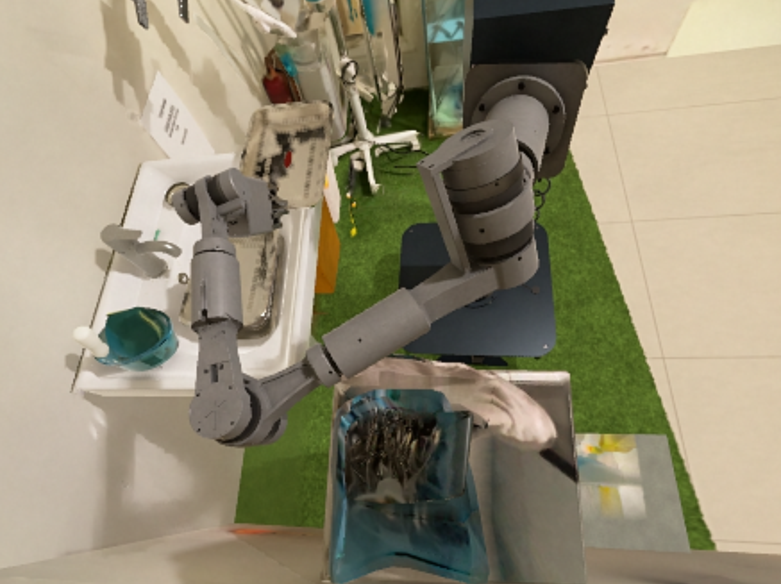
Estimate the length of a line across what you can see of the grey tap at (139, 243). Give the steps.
Real span ≈ 15.6 cm
Endpoints: (112, 223), (167, 264)
Span in the image = √((167 - 112)² + (264 - 223)²) = 69 px
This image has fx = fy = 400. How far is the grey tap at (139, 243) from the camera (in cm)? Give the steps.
Depth = focal length × real span / span in the image = 400 × 15.6 / 69 = 90.4 cm
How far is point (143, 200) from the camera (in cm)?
101.0
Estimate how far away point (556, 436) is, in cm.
69.0
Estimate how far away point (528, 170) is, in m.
0.422
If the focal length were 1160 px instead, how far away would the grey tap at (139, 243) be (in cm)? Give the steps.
Depth = focal length × real span / span in the image = 1160 × 15.6 / 69 = 262.3 cm
